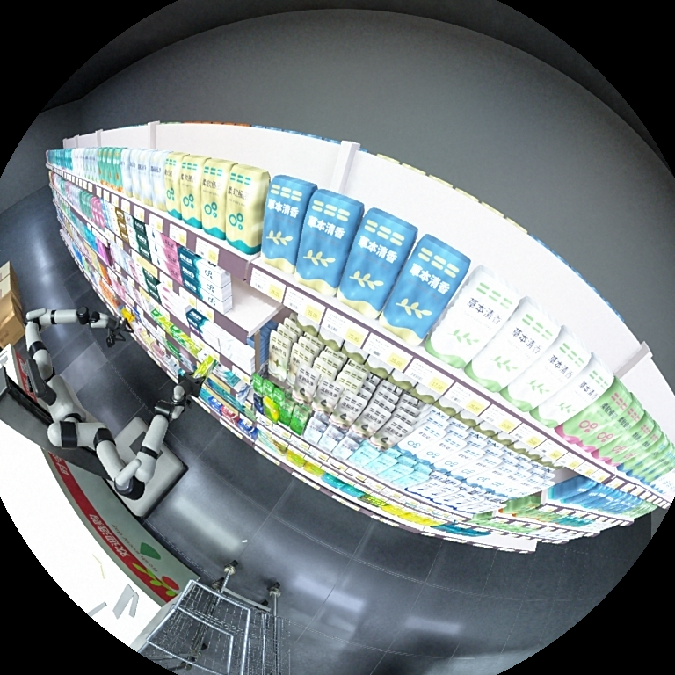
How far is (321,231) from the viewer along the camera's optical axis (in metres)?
0.407

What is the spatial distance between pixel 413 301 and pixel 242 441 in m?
1.550

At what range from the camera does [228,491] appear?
1.295 m

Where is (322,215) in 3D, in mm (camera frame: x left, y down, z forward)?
(25, -200, 390)

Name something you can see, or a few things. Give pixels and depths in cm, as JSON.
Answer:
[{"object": "metal shopping cart", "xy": [214, 597], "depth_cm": 75.2}, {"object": "pale packs", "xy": [335, 438], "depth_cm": 88.6}]

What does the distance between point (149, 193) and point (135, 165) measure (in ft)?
0.453

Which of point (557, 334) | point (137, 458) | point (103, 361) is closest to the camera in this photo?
point (557, 334)

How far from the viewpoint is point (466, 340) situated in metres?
0.406

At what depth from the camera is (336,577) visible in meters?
1.076

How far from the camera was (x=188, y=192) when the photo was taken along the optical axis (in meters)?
0.492

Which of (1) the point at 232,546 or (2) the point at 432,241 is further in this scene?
(1) the point at 232,546

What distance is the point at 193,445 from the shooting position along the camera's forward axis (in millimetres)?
1414

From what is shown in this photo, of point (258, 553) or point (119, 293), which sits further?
point (119, 293)

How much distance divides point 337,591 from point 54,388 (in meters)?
1.765

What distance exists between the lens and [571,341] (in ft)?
1.006

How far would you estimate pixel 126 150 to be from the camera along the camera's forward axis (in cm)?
50.8

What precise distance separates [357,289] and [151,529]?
5.873 ft

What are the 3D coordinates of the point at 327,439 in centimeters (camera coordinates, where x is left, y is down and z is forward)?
(3.8, 38.7, 92.8)
